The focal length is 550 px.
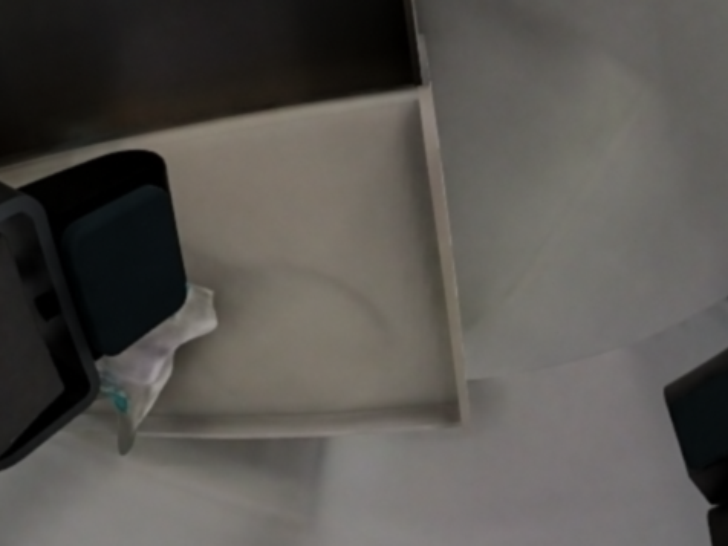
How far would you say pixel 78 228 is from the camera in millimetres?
65

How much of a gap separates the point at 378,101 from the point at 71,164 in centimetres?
10.8

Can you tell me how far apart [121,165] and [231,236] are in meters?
0.10

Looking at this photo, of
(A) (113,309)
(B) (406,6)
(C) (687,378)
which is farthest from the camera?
(B) (406,6)

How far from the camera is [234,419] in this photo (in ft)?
0.80

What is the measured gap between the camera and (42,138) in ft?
0.74

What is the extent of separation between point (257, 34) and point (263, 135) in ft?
0.21

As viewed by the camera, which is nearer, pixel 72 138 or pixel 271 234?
pixel 271 234

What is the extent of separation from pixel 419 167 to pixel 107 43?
0.14 metres

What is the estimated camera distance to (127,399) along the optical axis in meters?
0.22

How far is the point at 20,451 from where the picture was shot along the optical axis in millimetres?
66

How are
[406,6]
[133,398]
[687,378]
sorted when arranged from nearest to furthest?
1. [687,378]
2. [406,6]
3. [133,398]

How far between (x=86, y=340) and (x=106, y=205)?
2.0cm

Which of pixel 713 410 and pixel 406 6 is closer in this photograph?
pixel 713 410

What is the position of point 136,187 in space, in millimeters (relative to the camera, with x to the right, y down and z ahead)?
(-33, -12, 75)

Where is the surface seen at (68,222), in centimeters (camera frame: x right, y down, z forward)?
(-3.9, -0.6, 6.6)

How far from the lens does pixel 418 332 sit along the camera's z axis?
0.20 m

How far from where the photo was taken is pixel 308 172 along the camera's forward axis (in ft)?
0.55

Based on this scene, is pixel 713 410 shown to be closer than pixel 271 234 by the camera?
Yes

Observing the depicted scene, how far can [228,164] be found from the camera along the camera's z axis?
0.545 ft

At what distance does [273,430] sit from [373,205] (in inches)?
4.68

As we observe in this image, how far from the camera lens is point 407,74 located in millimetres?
201

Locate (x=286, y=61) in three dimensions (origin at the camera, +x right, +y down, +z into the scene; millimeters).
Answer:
(-31, -81, 202)
